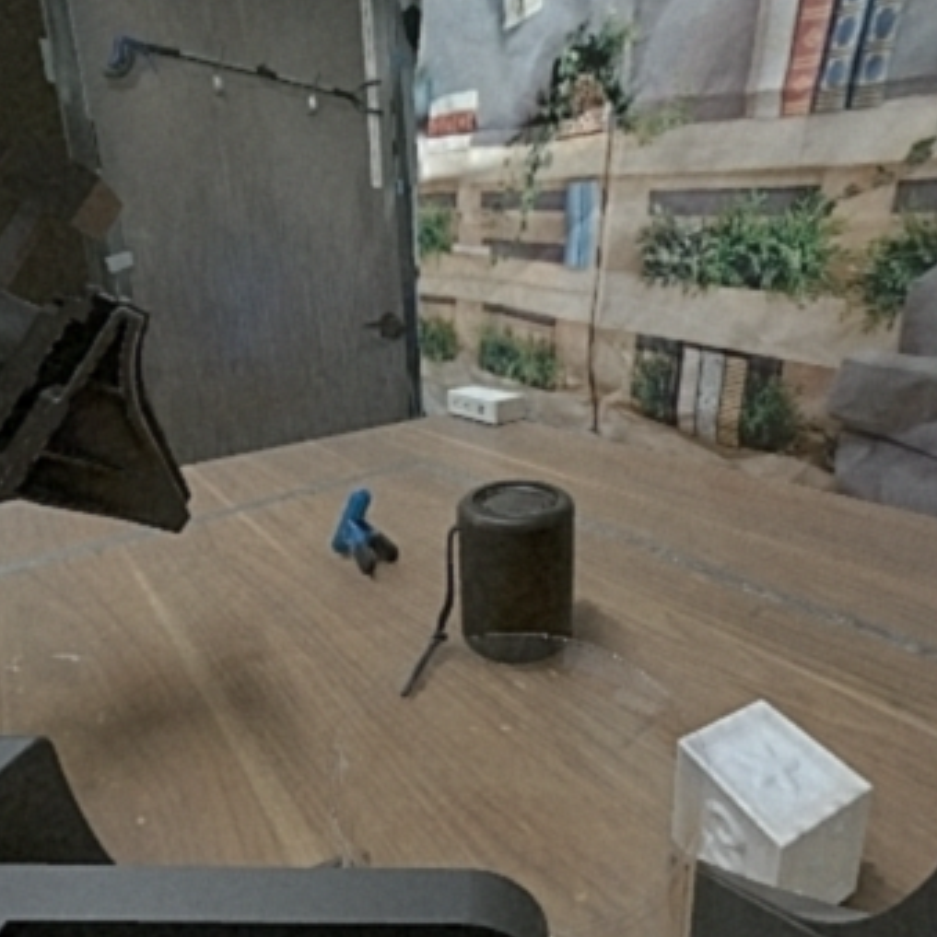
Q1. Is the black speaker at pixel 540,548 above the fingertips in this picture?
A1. yes

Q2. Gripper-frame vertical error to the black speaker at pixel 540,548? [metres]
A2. down: 0.015

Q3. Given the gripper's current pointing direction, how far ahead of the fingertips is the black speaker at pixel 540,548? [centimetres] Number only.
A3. 21.3

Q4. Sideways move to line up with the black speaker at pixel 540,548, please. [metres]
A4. right: 0.014

